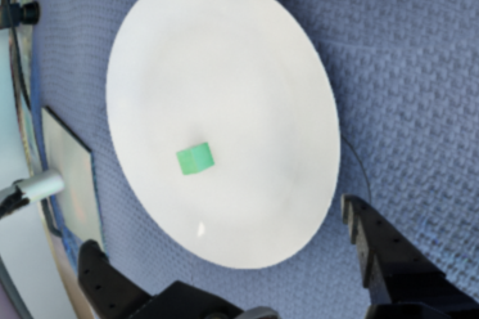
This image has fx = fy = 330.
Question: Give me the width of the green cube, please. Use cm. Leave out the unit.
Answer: 2.8

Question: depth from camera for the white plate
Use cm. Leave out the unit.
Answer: 26.2

